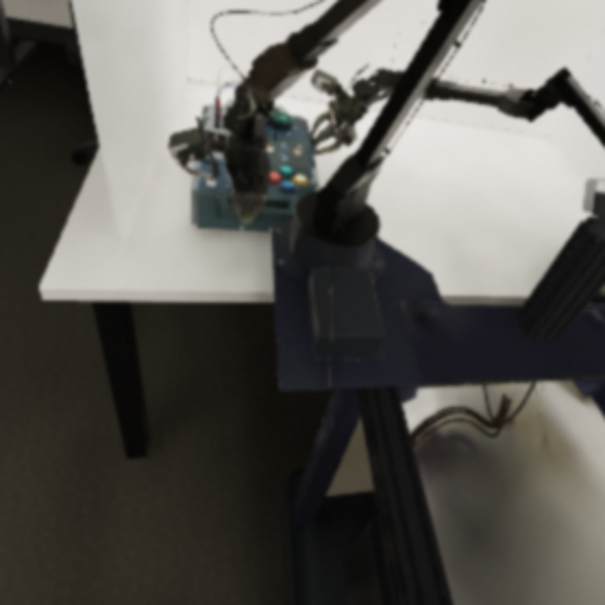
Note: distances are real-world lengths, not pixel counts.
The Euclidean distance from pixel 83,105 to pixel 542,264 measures 2.36 m.
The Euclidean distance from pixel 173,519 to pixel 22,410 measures 0.50 m.
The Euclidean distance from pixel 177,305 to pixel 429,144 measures 1.00 m.
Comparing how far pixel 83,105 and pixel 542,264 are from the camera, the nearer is pixel 542,264.
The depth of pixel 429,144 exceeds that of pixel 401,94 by 0.72 m.
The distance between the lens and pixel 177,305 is 1.67 m.
